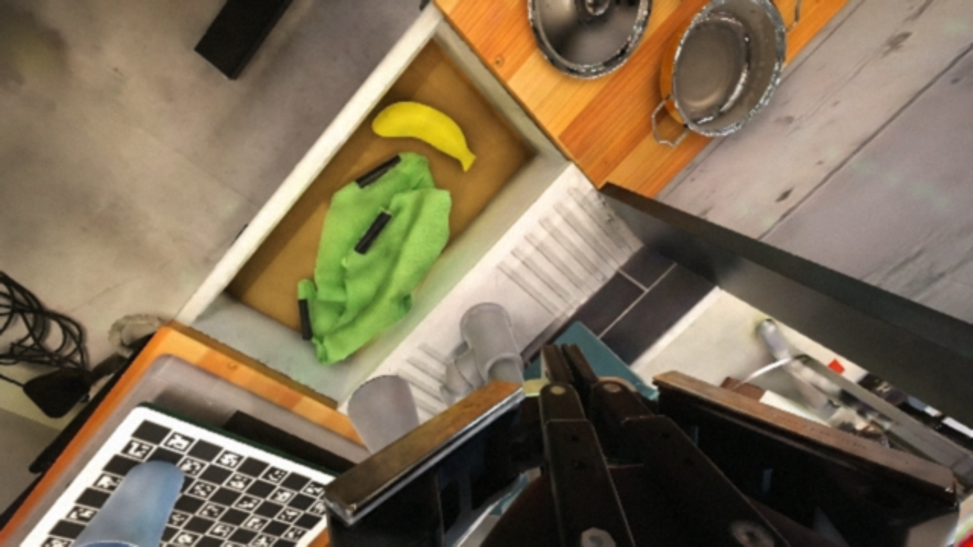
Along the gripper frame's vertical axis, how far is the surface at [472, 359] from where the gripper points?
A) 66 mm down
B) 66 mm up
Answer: A
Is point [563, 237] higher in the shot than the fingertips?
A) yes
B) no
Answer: A
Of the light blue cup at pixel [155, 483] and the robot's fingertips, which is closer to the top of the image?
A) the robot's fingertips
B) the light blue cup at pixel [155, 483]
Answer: A
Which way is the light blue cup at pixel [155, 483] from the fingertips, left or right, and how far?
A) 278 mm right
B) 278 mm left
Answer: B
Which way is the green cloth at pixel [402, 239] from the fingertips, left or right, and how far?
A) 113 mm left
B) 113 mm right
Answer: A
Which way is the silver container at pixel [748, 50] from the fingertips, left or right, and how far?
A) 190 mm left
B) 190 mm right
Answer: B
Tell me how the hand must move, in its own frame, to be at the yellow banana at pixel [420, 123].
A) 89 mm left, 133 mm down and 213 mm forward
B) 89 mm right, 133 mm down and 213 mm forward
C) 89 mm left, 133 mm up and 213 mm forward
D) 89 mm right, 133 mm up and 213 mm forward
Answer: C
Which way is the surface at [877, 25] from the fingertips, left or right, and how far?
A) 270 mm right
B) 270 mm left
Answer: A
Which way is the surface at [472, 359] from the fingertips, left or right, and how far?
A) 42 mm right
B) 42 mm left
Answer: B
